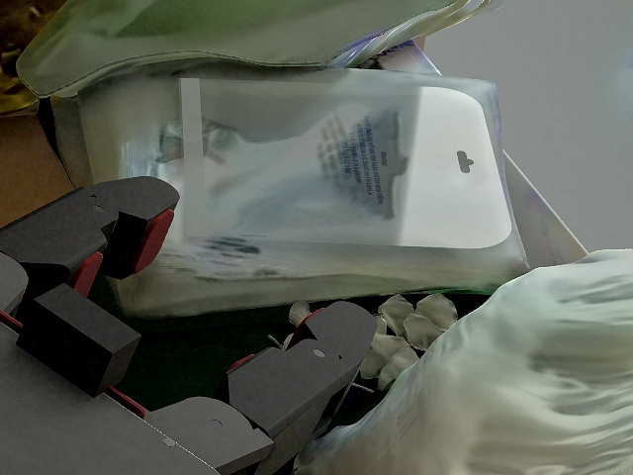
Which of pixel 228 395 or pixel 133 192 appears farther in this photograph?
pixel 133 192

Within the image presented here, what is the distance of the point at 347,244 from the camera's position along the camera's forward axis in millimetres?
825

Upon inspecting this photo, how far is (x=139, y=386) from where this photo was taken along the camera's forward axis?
77.1 centimetres

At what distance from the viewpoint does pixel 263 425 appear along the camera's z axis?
0.621 m

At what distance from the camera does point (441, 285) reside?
830 mm

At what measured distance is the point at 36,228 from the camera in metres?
0.679

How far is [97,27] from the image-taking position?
37.59 inches

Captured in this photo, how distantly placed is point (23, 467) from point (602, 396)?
1.072 ft

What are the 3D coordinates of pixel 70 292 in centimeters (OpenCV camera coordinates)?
(-10.0, 2.2, 59.8)

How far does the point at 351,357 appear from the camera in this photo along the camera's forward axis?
2.298ft

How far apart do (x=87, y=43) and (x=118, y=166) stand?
11.5cm

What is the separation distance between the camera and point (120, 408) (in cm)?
58.6

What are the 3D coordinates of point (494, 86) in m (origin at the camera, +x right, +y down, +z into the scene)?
(0.118, -0.100, 0.975)

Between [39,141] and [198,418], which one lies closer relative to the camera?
[198,418]

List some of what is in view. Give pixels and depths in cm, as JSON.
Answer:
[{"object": "pale grey-beige chunk", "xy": [437, 314], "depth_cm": 81.2}, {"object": "translucent rectangular packaging", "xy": [385, 158], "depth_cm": 88.9}]

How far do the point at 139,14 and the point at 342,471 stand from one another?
0.402m

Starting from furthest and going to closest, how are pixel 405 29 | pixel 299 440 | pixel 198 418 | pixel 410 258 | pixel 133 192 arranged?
pixel 405 29 → pixel 410 258 → pixel 133 192 → pixel 299 440 → pixel 198 418

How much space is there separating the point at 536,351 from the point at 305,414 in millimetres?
146
